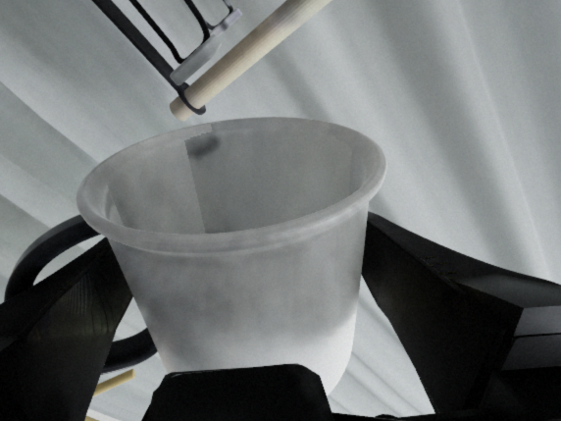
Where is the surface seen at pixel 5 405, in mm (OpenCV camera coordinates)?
(-57, 40, 54)

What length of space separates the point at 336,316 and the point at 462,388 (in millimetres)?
31

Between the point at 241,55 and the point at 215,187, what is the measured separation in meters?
0.068

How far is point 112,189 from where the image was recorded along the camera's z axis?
0.093 meters

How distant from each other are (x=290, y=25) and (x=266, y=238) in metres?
0.120

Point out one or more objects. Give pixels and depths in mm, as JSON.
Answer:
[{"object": "white cup", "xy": [243, 192], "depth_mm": 149}, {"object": "black wire rack", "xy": [184, 103], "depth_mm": 149}]

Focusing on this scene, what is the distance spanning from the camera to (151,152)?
114 mm

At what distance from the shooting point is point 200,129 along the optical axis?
0.418ft

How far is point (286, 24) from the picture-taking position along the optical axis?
129 millimetres

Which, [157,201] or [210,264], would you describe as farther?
[157,201]

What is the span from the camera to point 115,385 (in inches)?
11.13

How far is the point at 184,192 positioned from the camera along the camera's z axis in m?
0.134

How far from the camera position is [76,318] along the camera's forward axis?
7.5 cm

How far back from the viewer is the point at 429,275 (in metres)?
0.083

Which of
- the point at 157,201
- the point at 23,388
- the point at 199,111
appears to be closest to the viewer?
the point at 23,388

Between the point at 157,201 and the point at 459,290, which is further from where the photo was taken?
the point at 157,201

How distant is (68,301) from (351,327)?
0.294ft

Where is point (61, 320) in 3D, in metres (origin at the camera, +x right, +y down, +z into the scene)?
(-0.058, 0.029, 0.069)
